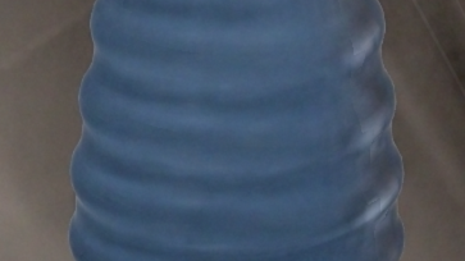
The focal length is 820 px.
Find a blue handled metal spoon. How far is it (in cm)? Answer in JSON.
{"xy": [200, 82], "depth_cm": 4.7}
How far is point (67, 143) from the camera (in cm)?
10.3
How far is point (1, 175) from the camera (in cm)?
10.4
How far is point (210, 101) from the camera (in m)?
0.048
